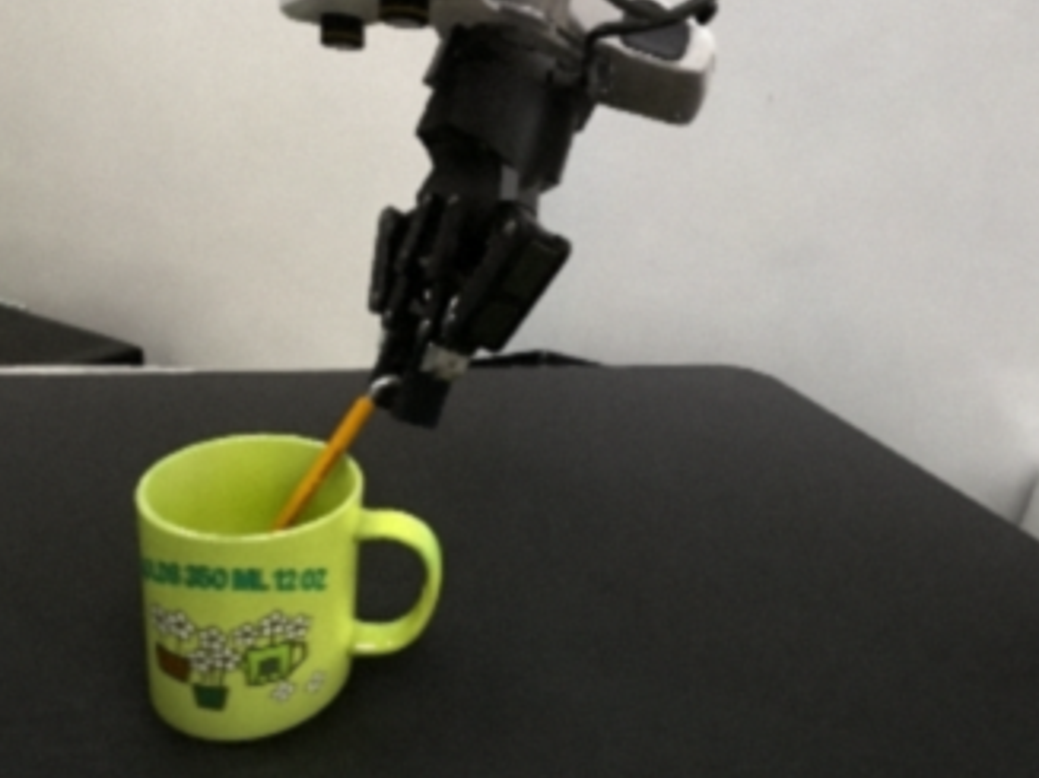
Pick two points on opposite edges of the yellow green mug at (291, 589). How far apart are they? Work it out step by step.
Actual span ~ 12.1 cm
Edges: (281, 435), (301, 720)
Span in the image = sqrt((301 - 281)**2 + (720 - 435)**2) = 286 px
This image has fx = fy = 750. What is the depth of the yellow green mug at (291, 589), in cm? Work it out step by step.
Depth = focal length * actual span / span in the image = 750 * 12.1 / 286 = 31.7 cm
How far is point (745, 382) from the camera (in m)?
0.795
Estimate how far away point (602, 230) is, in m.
1.139
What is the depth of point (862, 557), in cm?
49.4
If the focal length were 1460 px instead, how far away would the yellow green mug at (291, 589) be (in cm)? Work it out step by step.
Depth = focal length * actual span / span in the image = 1460 * 12.1 / 286 = 61.8 cm
